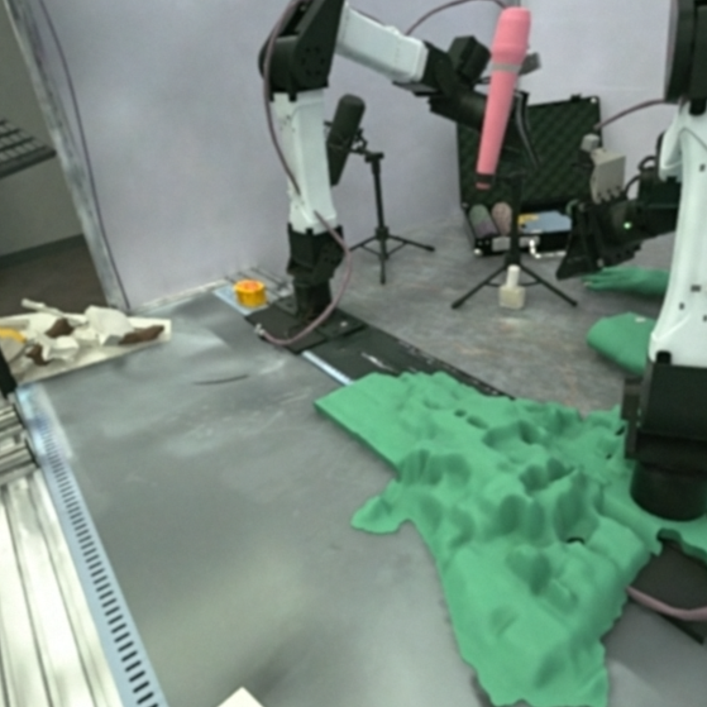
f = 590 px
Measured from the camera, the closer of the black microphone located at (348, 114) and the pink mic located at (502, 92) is the pink mic.
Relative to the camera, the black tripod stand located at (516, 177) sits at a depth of 89.8 cm.
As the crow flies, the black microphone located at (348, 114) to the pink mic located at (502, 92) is 32.0 cm.
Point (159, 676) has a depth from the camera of 45.3 cm.
